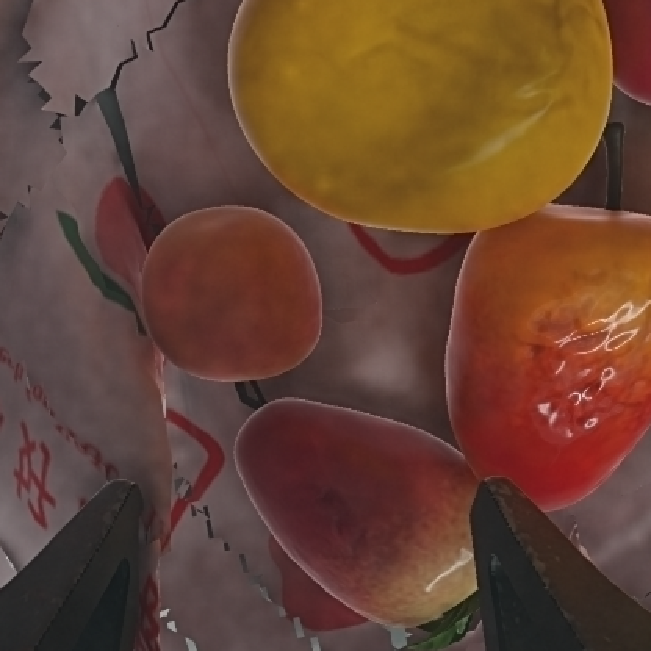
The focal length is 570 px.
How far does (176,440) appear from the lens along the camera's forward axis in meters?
0.16

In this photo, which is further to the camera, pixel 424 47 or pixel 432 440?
pixel 432 440

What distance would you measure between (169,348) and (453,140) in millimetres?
71

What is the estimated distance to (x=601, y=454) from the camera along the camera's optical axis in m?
0.10

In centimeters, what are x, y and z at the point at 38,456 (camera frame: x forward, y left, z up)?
(10.8, 5.9, -2.9)

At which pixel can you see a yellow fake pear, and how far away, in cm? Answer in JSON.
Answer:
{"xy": [442, 115], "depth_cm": 7.1}

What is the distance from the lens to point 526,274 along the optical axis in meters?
0.09

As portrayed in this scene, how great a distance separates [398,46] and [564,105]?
2.5 centimetres

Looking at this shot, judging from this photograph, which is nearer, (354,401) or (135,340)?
(135,340)

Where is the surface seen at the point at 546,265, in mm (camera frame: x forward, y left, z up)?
(89, -36, 9)

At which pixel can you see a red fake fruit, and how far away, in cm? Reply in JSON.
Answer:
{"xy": [620, 315], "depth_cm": 8.5}

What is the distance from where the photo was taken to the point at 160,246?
0.11 metres

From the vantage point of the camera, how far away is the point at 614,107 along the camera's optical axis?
0.359ft

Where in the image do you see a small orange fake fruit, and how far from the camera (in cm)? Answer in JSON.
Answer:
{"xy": [201, 265], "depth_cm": 10.5}

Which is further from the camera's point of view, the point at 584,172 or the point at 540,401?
the point at 584,172

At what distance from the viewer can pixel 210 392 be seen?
0.524 ft

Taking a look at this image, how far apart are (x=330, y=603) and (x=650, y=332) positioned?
136 mm

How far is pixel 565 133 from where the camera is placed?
72 millimetres

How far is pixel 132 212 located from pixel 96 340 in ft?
0.14

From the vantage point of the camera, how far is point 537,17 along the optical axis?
0.209 ft
